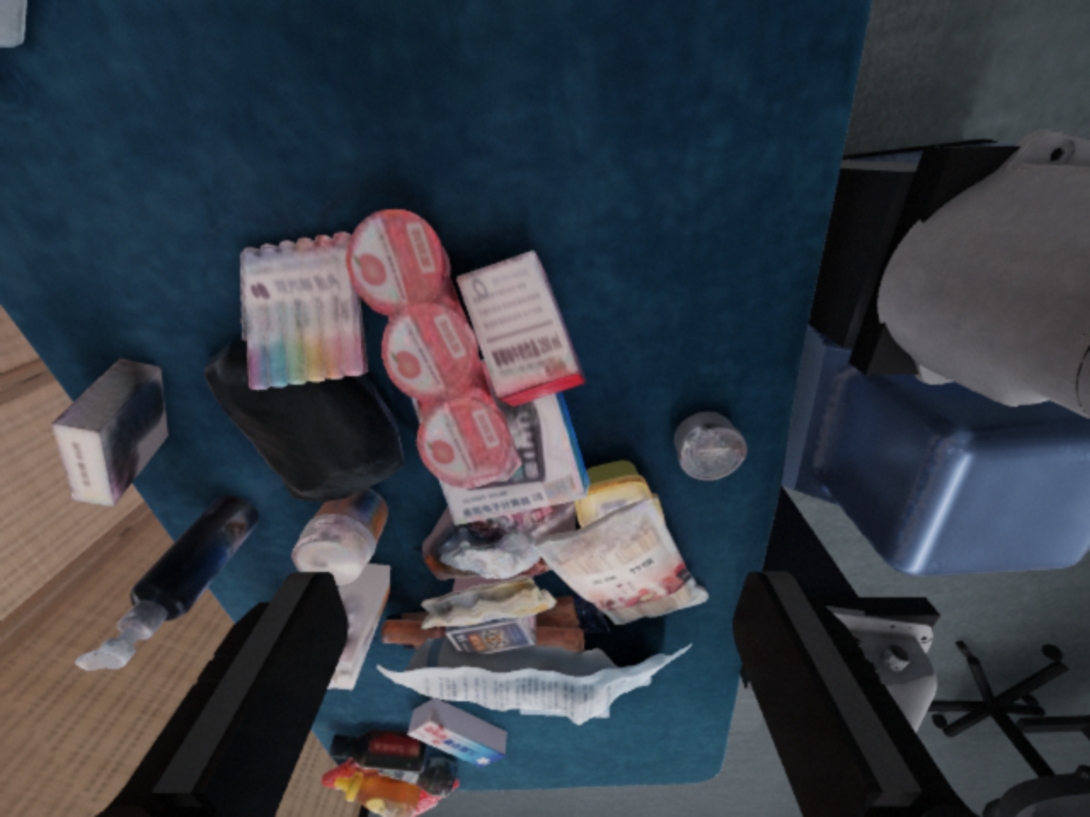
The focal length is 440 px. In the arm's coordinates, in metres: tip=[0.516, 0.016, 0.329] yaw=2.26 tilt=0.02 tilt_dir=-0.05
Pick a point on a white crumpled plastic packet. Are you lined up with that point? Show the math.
White crumpled plastic packet: at (503, 565)
Going straight down, the gripper lands at: (549, 267)
Error right in the image ≈ -0.044 m
Error up in the image ≈ -0.283 m
Image right, in the arm's axes = (cos(yaw), sin(yaw)) = (cos(2.26), sin(2.26)) = (-0.636, 0.772)
Image up, in the arm's axes = (-sin(yaw), cos(yaw)) = (-0.772, -0.636)
Move = error right * image right + error up * image up = -0.044 * (-0.636, 0.772) + (-0.283) * (-0.772, -0.636) = (0.246, 0.146) m
Target = tip + move = (0.516, 0.016) + (0.246, 0.146) = (0.762, 0.162) m
Distance to move = sqrt(0.246^2 + 0.146^2) = 0.286 m
Lined up (within 0.02 m)? 0.286 >= 0.02, so no
